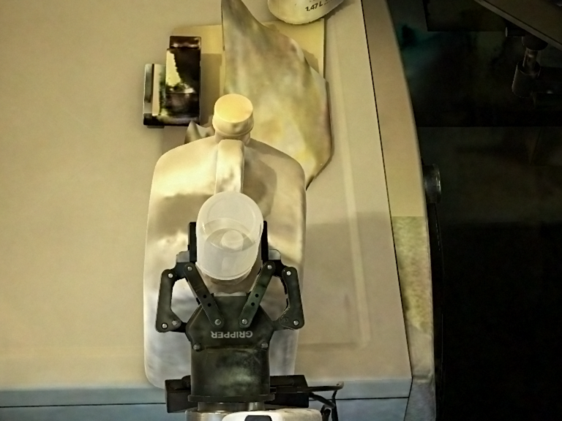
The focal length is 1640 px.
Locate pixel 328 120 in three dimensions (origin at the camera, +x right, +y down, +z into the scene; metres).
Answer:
(0.057, -0.109, 1.995)

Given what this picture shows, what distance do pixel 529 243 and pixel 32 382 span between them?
5.286ft

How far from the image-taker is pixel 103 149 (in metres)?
1.958

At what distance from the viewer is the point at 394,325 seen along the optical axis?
1819 millimetres

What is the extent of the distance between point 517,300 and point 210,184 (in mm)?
1528

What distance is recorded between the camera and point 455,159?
330.1 cm

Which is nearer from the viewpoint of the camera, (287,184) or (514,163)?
(287,184)

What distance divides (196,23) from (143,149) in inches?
8.72

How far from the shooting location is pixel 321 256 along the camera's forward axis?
1.876 m

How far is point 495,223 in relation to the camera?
3.199m

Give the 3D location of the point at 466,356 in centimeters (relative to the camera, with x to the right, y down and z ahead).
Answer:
(34.0, 26.7, 300.6)

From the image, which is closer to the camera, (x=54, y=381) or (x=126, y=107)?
(x=54, y=381)

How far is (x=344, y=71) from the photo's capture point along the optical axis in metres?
2.056

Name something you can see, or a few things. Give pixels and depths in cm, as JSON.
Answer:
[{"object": "dark box", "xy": [181, 78], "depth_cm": 196.1}, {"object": "clear measuring cup", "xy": [230, 219], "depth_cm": 153.1}]

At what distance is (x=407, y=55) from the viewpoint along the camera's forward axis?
10.384 ft

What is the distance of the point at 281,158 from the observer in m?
1.717

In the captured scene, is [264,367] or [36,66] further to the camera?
[36,66]

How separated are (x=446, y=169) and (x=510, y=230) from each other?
0.192m
